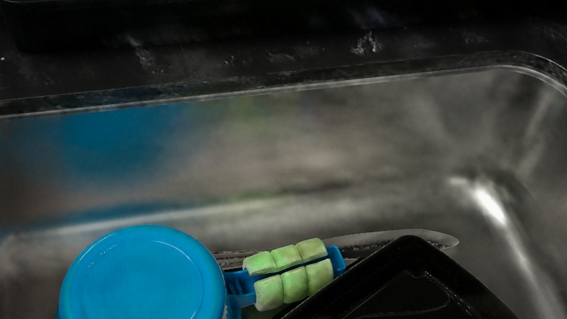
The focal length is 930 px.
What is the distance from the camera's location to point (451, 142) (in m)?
0.666

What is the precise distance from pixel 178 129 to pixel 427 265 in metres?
0.181

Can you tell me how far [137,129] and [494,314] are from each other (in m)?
0.249

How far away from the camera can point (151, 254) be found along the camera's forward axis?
1.895 feet

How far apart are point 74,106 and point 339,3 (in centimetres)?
17.2

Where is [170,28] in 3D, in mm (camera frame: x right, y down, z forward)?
(-68, -79, 557)

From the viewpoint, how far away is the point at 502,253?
2.191 ft

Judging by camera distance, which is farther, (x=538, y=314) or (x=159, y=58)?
(x=538, y=314)

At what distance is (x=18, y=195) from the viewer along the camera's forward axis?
59.9 centimetres

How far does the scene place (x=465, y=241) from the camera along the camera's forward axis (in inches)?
26.53

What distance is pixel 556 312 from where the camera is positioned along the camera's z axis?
2.057 ft

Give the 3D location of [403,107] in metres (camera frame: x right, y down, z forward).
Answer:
(0.081, -0.035, 0.623)

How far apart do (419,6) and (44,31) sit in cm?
23.1

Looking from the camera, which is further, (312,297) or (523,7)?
(523,7)

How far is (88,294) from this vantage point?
0.560 m

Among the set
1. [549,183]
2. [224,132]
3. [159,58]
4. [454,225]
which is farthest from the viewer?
[454,225]

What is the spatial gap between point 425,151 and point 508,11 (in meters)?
0.117

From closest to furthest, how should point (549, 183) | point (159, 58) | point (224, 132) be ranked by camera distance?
point (159, 58) → point (224, 132) → point (549, 183)

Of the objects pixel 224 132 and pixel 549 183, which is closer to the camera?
pixel 224 132

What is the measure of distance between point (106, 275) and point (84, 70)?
12.6cm

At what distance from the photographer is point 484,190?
690 millimetres

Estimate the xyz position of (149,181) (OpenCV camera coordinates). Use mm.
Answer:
(-90, 15, 622)

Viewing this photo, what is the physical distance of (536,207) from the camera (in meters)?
0.661
